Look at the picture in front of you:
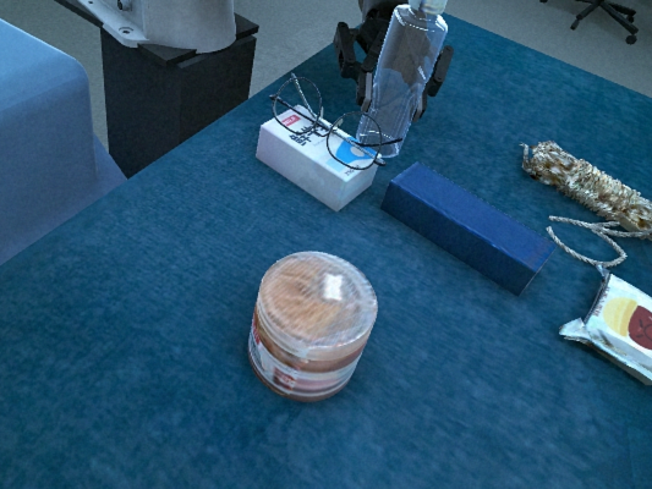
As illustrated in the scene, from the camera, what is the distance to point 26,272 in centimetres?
40.5

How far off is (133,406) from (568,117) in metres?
0.69

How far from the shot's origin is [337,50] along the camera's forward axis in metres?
0.61

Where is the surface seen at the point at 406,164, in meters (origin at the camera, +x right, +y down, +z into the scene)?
(0.089, -0.089, 0.610)

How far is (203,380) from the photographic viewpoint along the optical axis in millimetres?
376

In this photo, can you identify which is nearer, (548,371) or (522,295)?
(548,371)

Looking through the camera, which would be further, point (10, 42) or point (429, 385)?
point (10, 42)

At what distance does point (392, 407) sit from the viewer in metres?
0.39

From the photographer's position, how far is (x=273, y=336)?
345 mm

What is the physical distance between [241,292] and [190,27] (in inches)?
14.92

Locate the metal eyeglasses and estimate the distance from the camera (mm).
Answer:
(302, 99), 524 mm

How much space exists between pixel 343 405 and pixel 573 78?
72.7cm

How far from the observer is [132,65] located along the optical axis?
696 mm

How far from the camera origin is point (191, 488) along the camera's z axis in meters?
0.33

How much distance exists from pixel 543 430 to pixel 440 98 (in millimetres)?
466

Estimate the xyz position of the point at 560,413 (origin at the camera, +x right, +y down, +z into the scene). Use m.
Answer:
(0.180, 0.130, 0.423)

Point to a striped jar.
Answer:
(327, 374)

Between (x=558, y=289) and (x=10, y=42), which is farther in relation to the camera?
(x=10, y=42)

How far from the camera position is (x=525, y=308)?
49.3 cm
